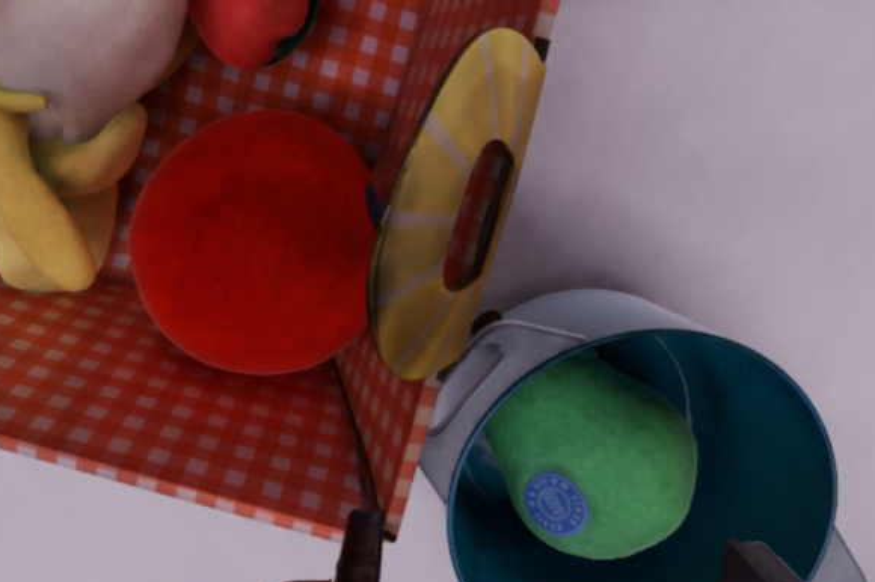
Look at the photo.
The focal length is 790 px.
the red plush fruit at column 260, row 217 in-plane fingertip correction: left: 68 mm, then up: 67 mm
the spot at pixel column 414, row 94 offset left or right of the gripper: left: 28 mm
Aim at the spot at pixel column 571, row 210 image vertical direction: up
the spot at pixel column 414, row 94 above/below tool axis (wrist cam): up: 103 mm
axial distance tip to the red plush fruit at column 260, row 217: 55 mm
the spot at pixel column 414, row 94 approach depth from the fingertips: 107 mm
